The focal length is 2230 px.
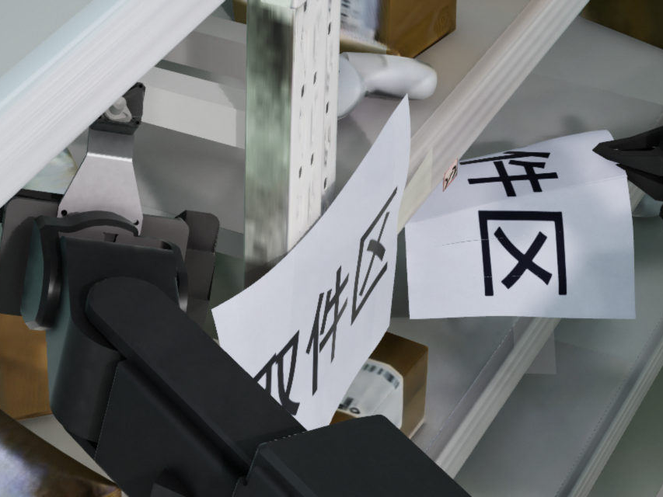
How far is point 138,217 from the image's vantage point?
123.4 cm

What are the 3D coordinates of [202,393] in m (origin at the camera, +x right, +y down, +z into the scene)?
(-0.060, 0.068, 1.044)

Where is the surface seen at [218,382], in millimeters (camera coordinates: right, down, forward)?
(-53, 63, 1055)

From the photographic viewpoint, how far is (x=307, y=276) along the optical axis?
1.468 metres

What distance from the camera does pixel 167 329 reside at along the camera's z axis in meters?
1.079

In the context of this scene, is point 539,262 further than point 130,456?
Yes

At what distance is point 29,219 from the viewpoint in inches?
48.19

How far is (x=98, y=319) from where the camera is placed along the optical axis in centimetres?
107.9

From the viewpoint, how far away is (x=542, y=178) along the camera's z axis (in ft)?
6.523

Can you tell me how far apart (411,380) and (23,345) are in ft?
2.016

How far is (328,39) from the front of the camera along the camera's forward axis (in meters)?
1.456

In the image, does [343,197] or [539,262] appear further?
[539,262]

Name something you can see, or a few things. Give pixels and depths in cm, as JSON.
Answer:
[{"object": "white paper sign", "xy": [314, 365], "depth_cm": 153.0}]

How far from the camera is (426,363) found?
1963 millimetres

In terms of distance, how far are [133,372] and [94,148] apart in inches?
7.94

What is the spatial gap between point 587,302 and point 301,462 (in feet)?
3.326

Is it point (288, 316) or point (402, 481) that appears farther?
point (288, 316)

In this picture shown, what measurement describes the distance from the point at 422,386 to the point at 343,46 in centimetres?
33.8
